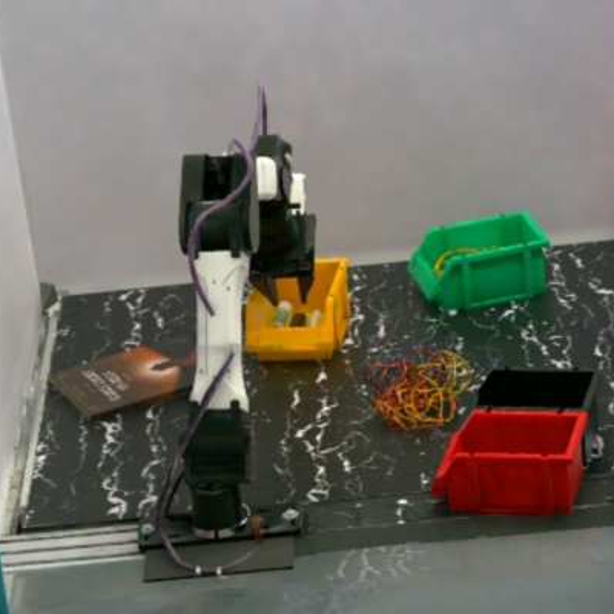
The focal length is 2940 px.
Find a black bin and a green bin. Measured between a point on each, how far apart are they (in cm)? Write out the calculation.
Black bin: at (493, 390), depth ≈ 374.3 cm
Green bin: at (487, 287), depth ≈ 409.1 cm
Offset in the image plane ≈ 13.5 cm
Depth offset = 409.1 - 374.3 = 34.8 cm
Total distance = √(offset in the image plane² + depth offset²) = √(13.5² + 34.8²) = 37.3 cm
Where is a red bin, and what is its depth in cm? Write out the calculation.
Pixel: (484, 481)
Opposite edges: (443, 460), (582, 465)
Span in pixels = √((582 - 443)² + (465 - 460)²) = 139 px
Physical span ≈ 17.1 cm
Depth = focal length × physical span / span in pixels = 2940 × 17.1 / 139 = 361.7 cm
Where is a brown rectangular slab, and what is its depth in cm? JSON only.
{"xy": [122, 375], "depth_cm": 400.3}
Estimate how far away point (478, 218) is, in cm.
425.9
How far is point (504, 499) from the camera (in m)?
3.549
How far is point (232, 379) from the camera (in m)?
3.547
